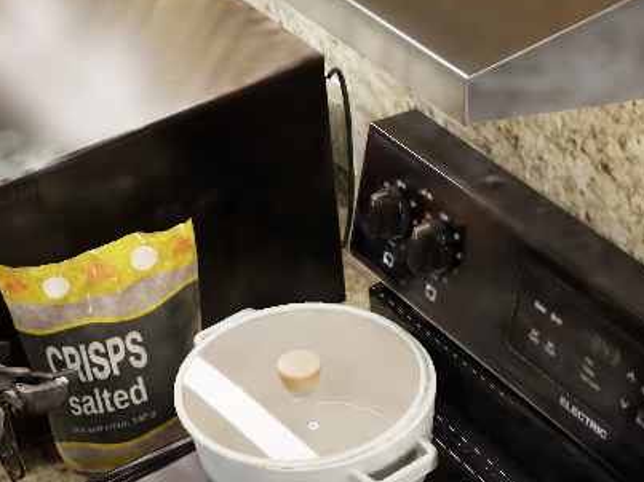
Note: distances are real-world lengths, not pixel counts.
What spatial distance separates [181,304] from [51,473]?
0.802 ft

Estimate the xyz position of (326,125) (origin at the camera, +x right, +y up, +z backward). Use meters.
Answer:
(0.005, 0.127, -2.157)

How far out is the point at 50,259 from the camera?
203.1cm

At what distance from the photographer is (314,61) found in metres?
2.106

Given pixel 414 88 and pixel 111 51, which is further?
pixel 111 51

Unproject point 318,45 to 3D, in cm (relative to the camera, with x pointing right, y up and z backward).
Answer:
(-0.4, 22.1, -223.1)

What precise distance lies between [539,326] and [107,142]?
49.4 centimetres

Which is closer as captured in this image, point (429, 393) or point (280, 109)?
point (429, 393)

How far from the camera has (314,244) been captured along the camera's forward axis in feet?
7.310

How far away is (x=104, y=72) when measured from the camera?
83.43 inches

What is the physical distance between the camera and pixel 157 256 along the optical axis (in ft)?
6.593

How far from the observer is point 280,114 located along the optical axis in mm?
2114

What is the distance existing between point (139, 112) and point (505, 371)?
0.480 metres

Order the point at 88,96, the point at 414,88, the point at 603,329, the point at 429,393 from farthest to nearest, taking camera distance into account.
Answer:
the point at 88,96 > the point at 429,393 > the point at 603,329 > the point at 414,88

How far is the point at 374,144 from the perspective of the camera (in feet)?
6.511

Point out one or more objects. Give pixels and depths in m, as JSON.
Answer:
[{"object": "cookware", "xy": [258, 415], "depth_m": 1.874}]

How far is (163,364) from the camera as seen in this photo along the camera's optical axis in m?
2.042

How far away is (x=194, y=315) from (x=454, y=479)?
0.328 metres
